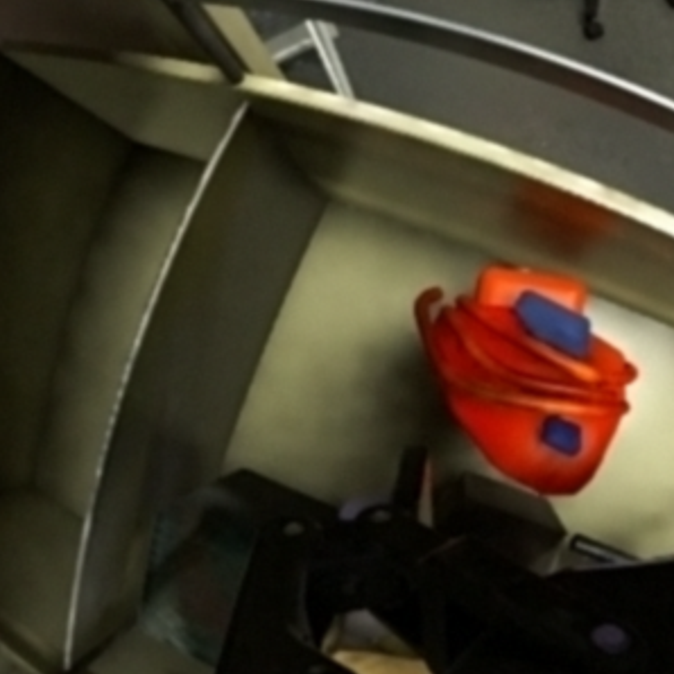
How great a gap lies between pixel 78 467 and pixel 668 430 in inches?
18.60

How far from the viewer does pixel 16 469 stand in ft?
1.325

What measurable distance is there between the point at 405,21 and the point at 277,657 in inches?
5.35

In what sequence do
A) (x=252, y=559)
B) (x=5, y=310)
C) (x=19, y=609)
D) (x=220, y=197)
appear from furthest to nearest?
(x=5, y=310) > (x=19, y=609) > (x=220, y=197) > (x=252, y=559)

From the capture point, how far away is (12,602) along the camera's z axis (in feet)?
0.903

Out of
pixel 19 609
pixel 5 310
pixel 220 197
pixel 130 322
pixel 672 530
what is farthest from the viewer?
pixel 130 322

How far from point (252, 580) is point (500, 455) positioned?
0.140 meters

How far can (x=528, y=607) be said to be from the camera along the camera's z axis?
0.225 feet

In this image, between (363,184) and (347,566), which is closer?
(347,566)

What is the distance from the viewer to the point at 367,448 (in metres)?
0.359

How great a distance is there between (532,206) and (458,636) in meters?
0.176

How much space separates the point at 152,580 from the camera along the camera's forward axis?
262mm

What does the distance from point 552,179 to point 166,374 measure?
200 mm

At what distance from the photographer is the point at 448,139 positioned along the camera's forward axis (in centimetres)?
18.3

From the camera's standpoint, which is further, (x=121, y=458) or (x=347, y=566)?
(x=121, y=458)

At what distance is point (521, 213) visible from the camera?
0.224 m

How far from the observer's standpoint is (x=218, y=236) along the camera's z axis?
253mm

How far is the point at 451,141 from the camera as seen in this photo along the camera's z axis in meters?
0.183

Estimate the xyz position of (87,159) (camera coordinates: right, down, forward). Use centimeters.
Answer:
(-20.3, -13.5, 37.4)

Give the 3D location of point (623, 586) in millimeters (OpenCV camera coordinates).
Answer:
(48, 45, 75)

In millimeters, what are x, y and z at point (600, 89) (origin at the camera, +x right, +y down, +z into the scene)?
(60, -61, 105)

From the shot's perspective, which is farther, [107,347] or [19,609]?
[107,347]

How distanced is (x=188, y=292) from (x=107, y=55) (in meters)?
0.128
